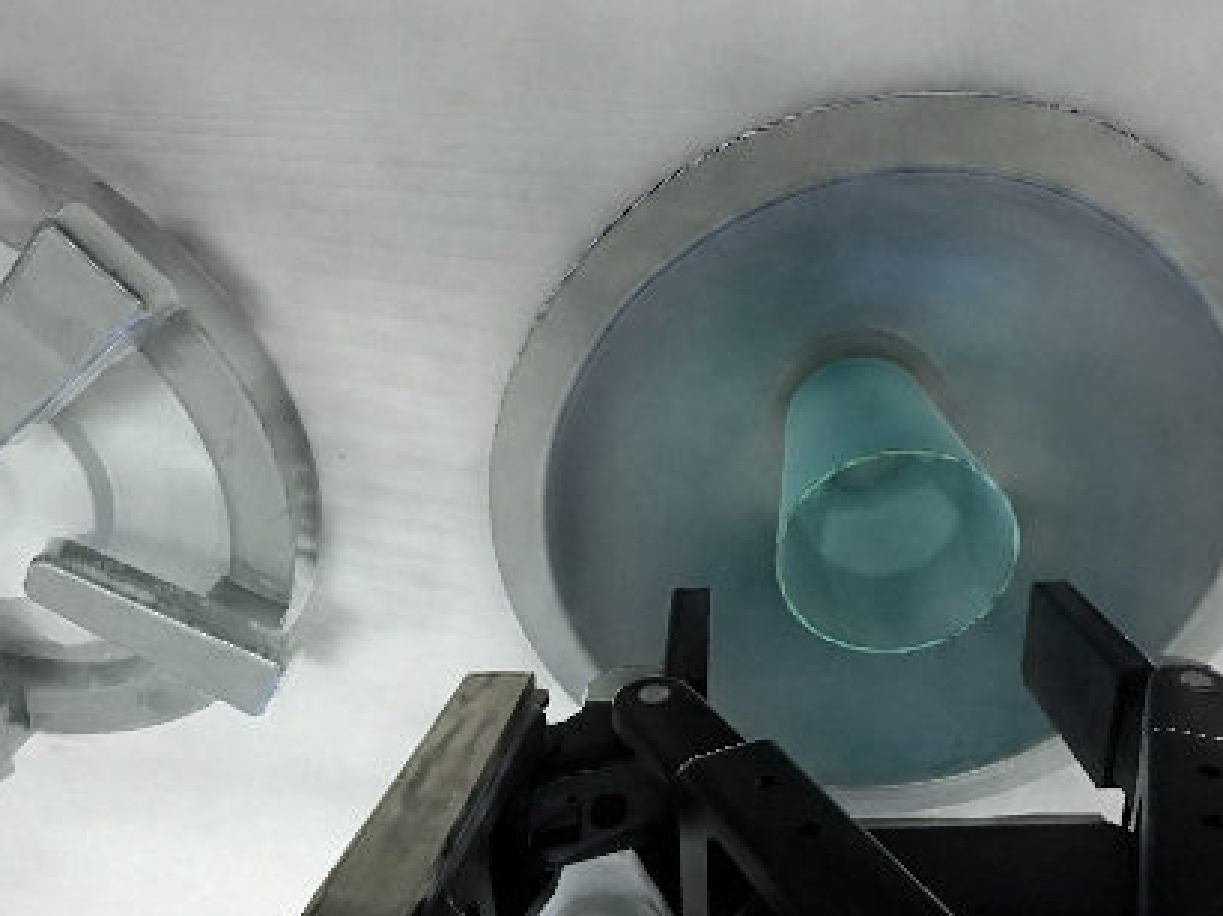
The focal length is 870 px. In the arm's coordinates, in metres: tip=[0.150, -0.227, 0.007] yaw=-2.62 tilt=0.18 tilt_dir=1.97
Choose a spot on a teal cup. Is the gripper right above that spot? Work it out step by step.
Teal cup: pixel (851, 481)
Where the gripper would land: (826, 454)
Error right in the picture ≈ 0.007 m
Error up in the picture ≈ -0.008 m
Picture right, in the arm's axes = (cos(yaw), sin(yaw)) = (cos(-2.62), sin(-2.62)) = (-0.867, -0.498)
Picture up, in the arm's axes = (-sin(yaw), cos(yaw)) = (0.498, -0.867)
Move = error right · picture right + error up · picture up = 0.007 · (-0.867, -0.498) + (-0.008) · (0.498, -0.867) = (-0.010, 0.003) m
Target = tip + move = (0.150, -0.227) + (-0.010, 0.003) = (0.140, -0.224) m
Distance to move = √((-0.010)² + 0.003²) = 0.010 m
Lined up (within 0.02 m)? 0.010 < 0.02, so yes
